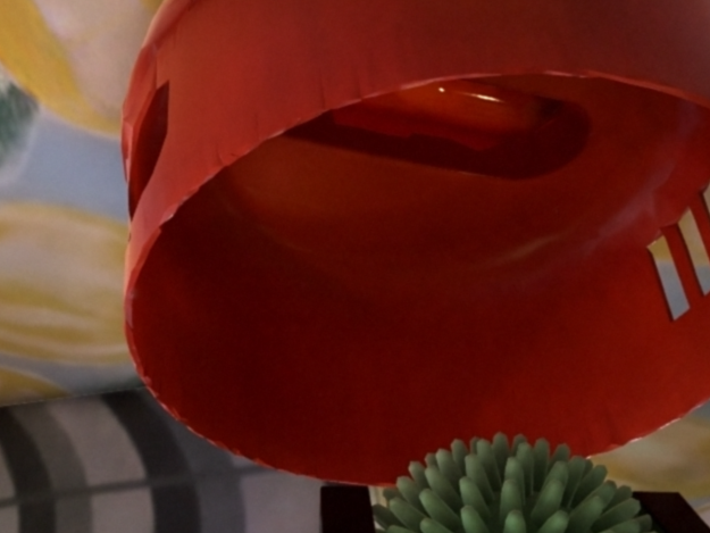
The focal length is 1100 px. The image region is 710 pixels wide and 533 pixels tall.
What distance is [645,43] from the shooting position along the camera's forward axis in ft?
0.520

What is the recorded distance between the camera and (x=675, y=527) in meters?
0.152

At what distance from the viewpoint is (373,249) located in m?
0.261

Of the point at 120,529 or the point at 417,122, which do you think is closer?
the point at 417,122

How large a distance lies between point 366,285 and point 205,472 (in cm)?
8.1

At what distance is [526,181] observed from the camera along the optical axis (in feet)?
0.809

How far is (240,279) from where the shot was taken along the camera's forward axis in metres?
0.251

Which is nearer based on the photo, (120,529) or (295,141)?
(295,141)

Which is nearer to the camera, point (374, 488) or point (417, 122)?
point (417, 122)

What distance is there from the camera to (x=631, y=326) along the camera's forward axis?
0.801 feet

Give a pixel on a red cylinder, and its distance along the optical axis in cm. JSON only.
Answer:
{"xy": [402, 185], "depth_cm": 24.3}

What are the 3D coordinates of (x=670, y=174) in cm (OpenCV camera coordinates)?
(6.6, -2.0, 24.0)

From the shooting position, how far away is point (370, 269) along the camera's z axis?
265 mm

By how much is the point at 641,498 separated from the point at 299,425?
0.307 ft

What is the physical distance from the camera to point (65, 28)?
0.222 metres

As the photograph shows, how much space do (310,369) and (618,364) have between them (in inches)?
2.62

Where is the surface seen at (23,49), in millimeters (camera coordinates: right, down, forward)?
(-70, -46, 225)

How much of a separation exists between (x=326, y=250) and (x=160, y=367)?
2.51 inches
